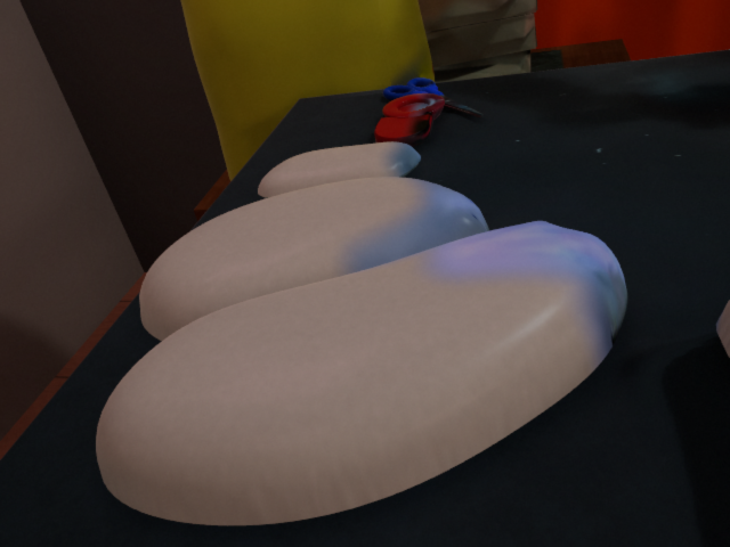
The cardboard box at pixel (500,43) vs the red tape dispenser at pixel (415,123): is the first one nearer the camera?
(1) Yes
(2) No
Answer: 2
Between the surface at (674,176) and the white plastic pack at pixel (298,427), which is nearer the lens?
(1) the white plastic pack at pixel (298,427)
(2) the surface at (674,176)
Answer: 1
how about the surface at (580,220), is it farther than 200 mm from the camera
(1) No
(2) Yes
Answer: 2
